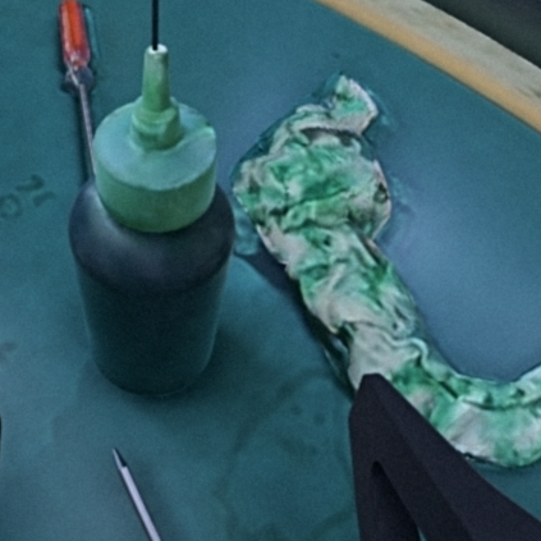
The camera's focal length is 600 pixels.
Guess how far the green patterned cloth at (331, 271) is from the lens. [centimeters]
17.7
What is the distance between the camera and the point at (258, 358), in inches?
6.8
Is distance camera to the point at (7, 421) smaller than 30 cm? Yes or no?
Yes
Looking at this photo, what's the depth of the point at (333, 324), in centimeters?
17.4
